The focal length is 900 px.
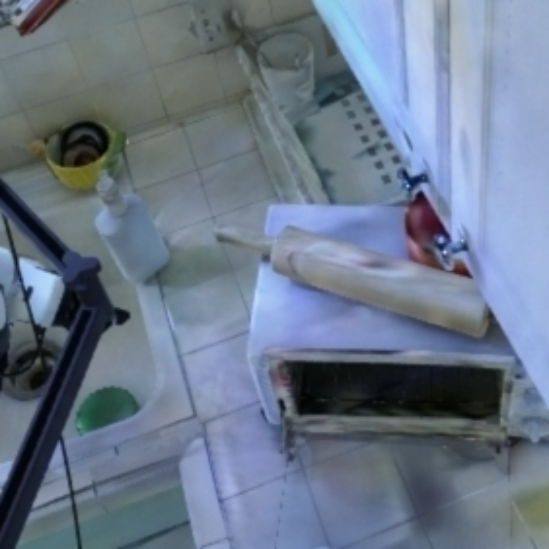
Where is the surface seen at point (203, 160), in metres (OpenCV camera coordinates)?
(-0.120, -0.195, 1.523)

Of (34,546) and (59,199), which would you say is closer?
(34,546)

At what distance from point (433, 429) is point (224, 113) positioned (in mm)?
705

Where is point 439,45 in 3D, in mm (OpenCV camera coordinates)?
(114, -158, 603)

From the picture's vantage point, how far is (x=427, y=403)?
116.6 cm

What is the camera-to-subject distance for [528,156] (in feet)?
1.679

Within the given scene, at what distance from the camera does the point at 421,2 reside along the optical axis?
600 millimetres

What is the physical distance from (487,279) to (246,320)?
0.675 metres

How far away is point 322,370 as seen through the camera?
1.219m

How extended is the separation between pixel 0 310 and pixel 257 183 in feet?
1.763

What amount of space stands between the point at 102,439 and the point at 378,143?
62.3 cm

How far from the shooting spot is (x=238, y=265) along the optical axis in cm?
138.6

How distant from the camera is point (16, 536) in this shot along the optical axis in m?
0.760

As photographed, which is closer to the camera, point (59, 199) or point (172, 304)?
point (172, 304)

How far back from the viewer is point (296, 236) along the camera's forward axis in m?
1.068

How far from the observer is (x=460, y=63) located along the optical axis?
1.858 ft
